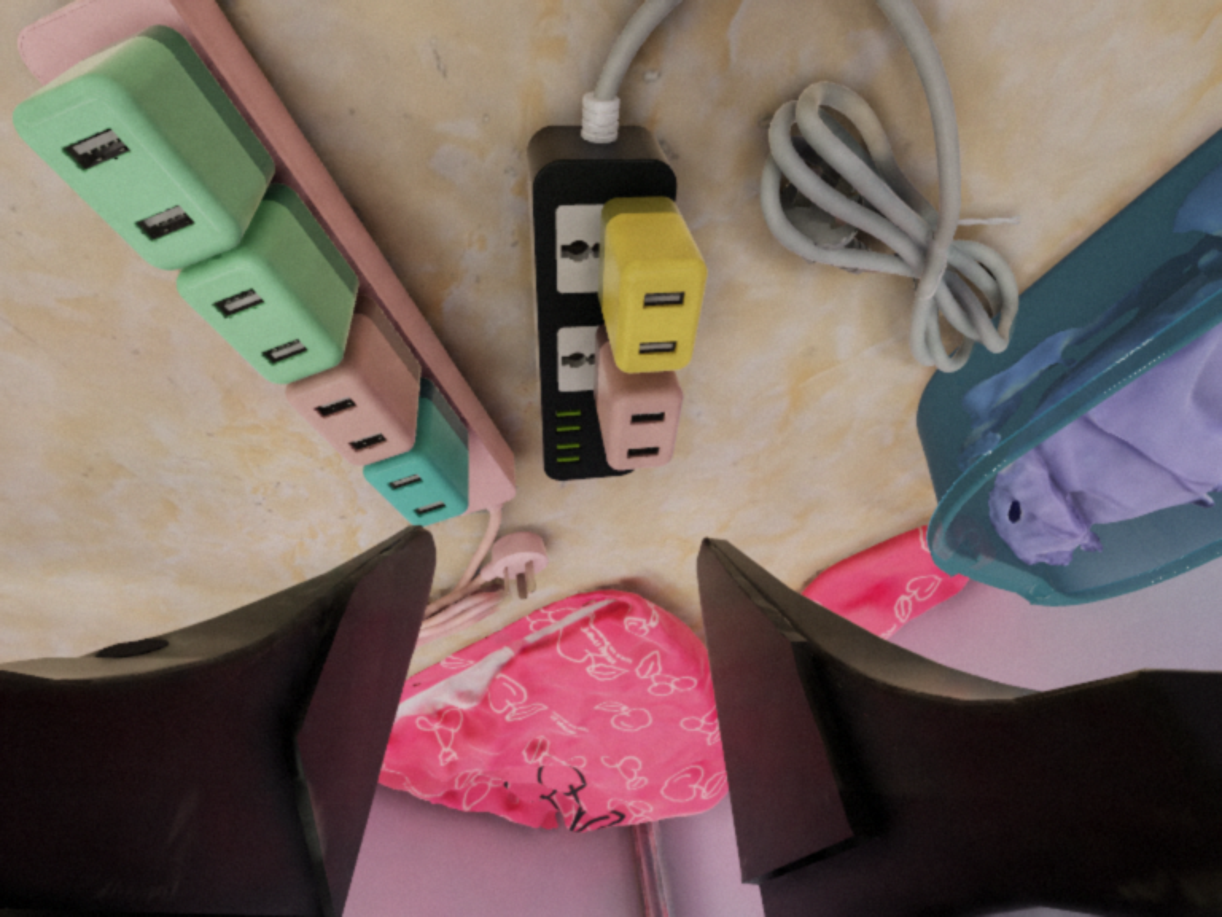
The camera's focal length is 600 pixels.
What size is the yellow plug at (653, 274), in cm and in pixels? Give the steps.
True size ≈ 5.8 cm
Opposite edges: (653, 197), (653, 372)
Size in pixels = 372 - 197 = 175 px
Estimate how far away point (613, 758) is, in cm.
57.5
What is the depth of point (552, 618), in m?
0.47
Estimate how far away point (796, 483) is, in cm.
39.6
